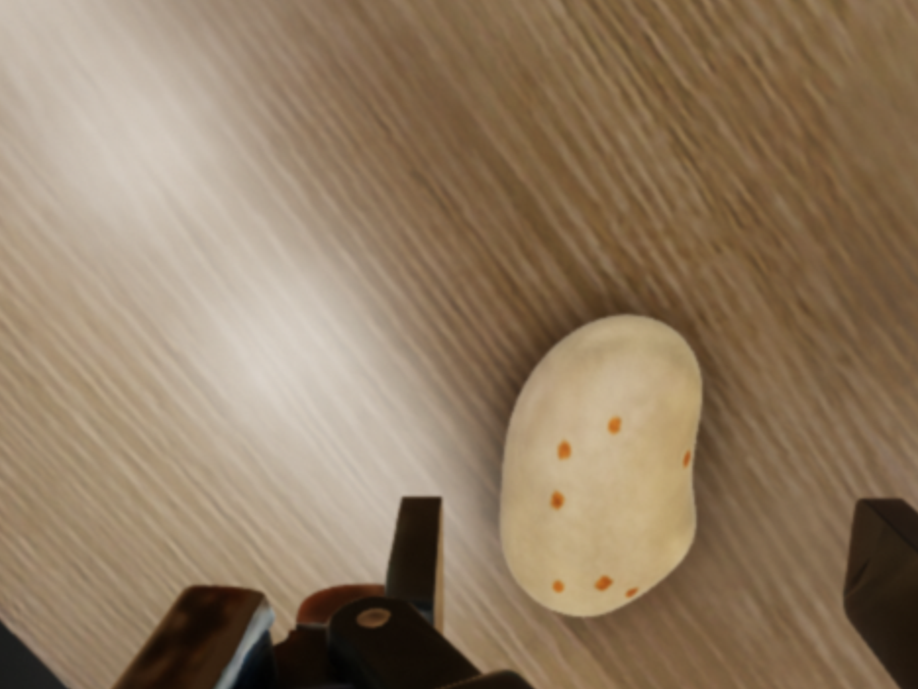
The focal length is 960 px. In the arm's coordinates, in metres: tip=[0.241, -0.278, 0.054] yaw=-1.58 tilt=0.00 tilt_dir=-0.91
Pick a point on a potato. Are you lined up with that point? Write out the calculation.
Potato: pixel (609, 505)
Going straight down, the gripper lands at: (625, 494)
Offset right in the picture ≈ -0.003 m
Offset up in the picture ≈ -0.002 m
Picture right, in the arm's axes = (cos(yaw), sin(yaw)) = (cos(-1.58), sin(-1.58)) = (-0.009, -1.000)
Picture up, in the arm's axes = (-sin(yaw), cos(yaw)) = (1.000, -0.009)
Move = offset right × picture right + offset up × picture up = -0.003 × (-0.009, -1.000) + (-0.002) × (1.000, -0.009) = (-0.002, 0.003) m
Target = tip + move = (0.241, -0.278) + (-0.002, 0.003) = (0.239, -0.275) m
Length of the move = √((-0.002)² + 0.003²) = 0.004 m
Lined up (within 0.02 m)? 0.004 < 0.02, so yes
